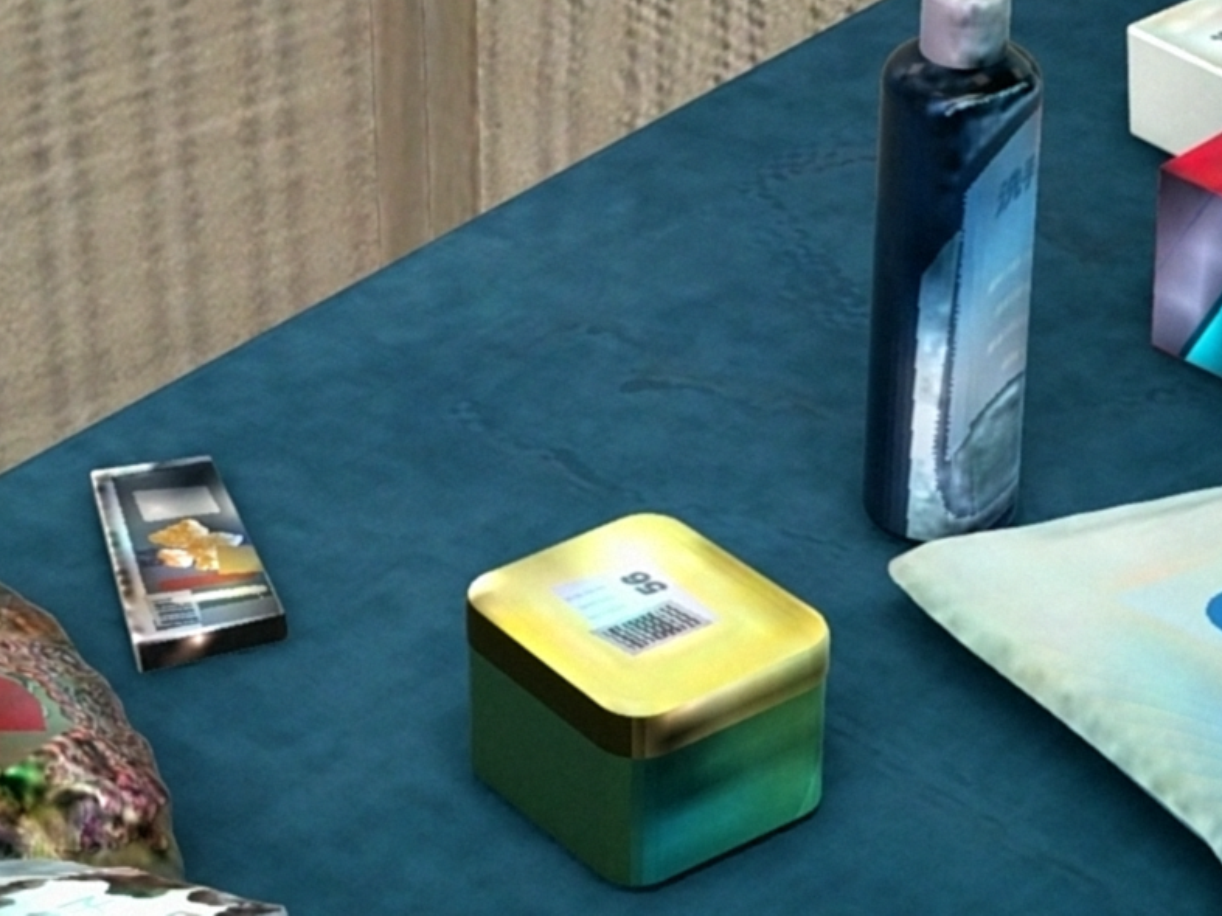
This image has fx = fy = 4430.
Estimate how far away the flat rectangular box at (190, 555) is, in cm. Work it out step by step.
True size: about 4.1 cm
Edge pixels: (115, 574), (249, 541)
Size in pixels = sqrt((249 - 115)^2 + (574 - 541)^2) = 138 px
Depth = focal length * true size / size in pixels = 4430 * 4.1 / 138 = 131.6 cm
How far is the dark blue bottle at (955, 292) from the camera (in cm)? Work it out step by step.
True size: about 4.5 cm
Edge pixels: (871, 288), (1029, 297)
Size in pixels = sqrt((1029 - 871)^2 + (297 - 288)^2) = 158 px
Depth = focal length * true size / size in pixels = 4430 * 4.5 / 158 = 126.2 cm
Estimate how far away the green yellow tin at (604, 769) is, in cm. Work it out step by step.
True size: about 9.5 cm
Edge pixels: (469, 756), (821, 792)
Size in pixels = sqrt((821 - 469)^2 + (792 - 756)^2) = 354 px
Depth = focal length * true size / size in pixels = 4430 * 9.5 / 354 = 118.9 cm
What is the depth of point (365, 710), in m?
1.23
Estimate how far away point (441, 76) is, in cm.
244.0
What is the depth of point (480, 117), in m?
2.47
